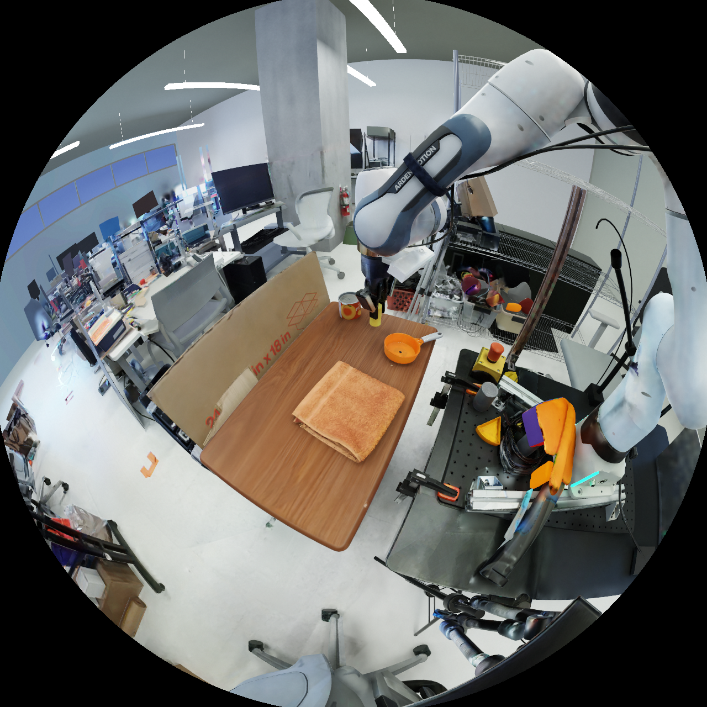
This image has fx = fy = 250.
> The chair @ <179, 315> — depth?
1034mm.
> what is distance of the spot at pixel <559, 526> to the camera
298mm.
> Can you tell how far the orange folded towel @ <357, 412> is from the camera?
469mm.
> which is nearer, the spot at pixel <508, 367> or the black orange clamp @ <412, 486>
The black orange clamp @ <412, 486>.
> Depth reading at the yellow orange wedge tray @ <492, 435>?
469mm.
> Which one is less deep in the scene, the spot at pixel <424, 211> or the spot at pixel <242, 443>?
The spot at pixel <424, 211>.
